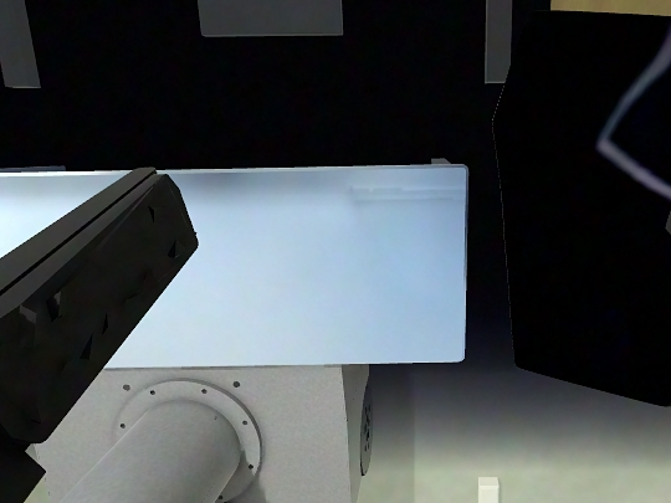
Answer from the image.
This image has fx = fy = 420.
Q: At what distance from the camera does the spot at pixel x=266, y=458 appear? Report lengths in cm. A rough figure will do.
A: 81
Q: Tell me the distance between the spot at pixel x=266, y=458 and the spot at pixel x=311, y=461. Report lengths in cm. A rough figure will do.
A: 8
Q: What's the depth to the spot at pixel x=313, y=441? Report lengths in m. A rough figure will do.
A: 0.78
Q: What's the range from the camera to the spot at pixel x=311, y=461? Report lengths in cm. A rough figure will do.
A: 79
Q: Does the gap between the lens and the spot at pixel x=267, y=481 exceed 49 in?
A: no
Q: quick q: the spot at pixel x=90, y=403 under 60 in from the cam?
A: yes
